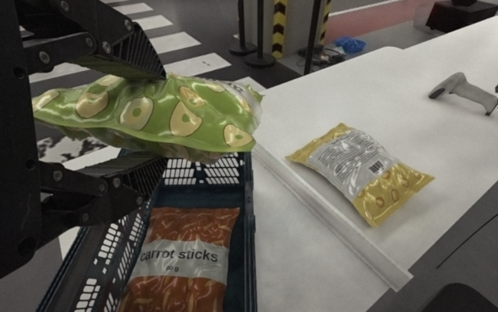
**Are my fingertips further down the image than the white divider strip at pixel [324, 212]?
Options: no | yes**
no

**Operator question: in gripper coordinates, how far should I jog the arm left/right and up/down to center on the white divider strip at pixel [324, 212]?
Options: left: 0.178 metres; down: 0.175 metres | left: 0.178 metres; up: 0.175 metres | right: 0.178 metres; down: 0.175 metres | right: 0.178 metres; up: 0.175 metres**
right: 0.178 metres; down: 0.175 metres

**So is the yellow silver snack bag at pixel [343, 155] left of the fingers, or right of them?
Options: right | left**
right

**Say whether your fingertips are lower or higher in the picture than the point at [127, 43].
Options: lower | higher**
lower

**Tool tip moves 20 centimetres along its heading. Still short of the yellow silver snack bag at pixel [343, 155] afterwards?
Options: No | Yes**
Yes

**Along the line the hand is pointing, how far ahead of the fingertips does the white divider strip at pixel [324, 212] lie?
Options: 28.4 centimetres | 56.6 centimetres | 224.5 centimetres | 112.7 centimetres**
28.4 centimetres

